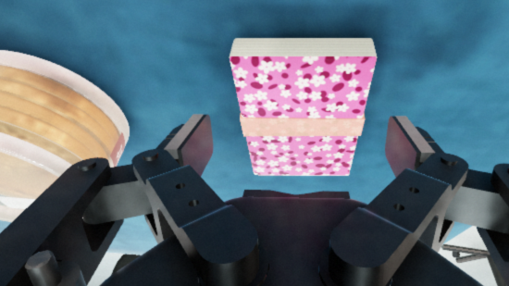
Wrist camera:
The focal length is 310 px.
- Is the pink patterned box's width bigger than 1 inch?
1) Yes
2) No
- 1
